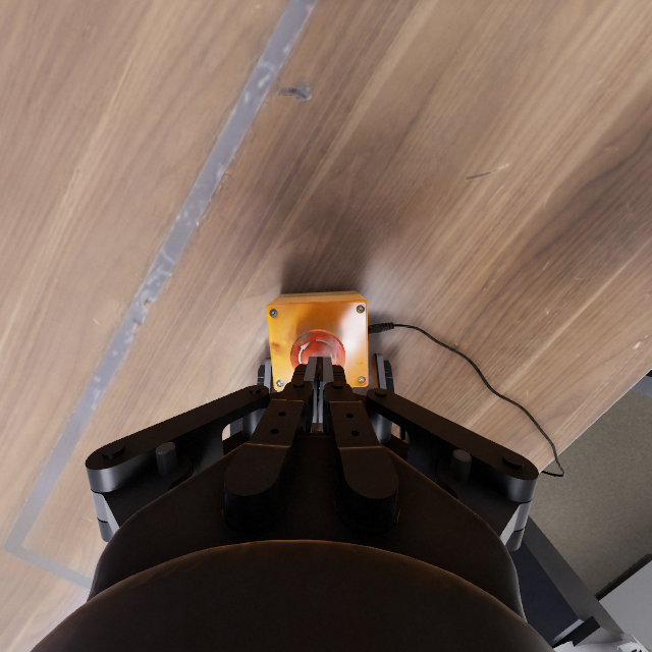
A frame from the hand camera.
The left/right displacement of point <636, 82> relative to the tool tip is ten inches to the right.
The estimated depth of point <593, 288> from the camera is ten inches.
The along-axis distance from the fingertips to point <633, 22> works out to four inches.
